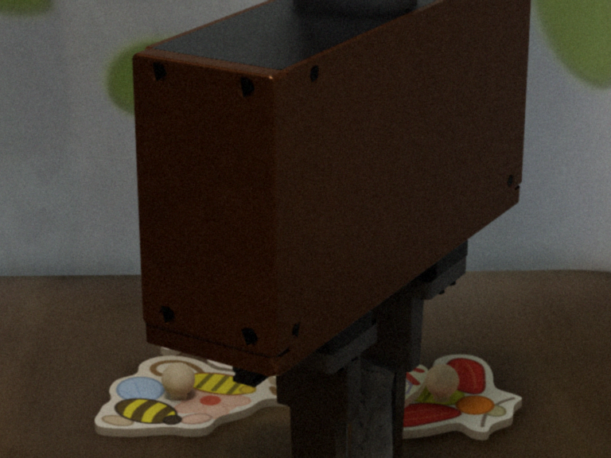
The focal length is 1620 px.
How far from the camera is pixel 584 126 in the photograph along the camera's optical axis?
0.722 m

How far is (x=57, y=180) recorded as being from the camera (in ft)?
2.387

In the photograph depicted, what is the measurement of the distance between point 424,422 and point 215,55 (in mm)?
224

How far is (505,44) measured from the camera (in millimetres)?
513

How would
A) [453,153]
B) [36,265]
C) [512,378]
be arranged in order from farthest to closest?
[36,265] → [512,378] → [453,153]

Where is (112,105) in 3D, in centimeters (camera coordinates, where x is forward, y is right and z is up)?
(71.2, -8.5, 5.4)

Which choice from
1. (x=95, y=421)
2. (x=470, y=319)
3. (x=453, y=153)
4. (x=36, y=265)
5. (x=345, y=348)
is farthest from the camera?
(x=36, y=265)

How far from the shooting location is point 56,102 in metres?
0.712

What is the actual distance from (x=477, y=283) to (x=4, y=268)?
21.4 centimetres

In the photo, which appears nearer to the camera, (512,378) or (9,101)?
(512,378)

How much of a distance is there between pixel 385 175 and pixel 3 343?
260 millimetres

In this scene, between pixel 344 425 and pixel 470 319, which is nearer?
pixel 344 425

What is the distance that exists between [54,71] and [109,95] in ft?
0.085

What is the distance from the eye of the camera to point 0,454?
579 mm

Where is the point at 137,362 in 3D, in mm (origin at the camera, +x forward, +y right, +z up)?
(648, -67, -53)

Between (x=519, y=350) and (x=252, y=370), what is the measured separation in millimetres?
251

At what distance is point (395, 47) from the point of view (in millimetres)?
449

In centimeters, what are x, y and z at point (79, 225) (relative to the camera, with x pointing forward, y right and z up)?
(73.1, -10.2, 0.2)

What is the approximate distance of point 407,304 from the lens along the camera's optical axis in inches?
20.17

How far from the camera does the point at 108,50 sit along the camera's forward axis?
70.2 cm

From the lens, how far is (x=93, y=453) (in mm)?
579

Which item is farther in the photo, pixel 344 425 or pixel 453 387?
pixel 453 387

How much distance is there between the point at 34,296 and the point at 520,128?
0.263 m
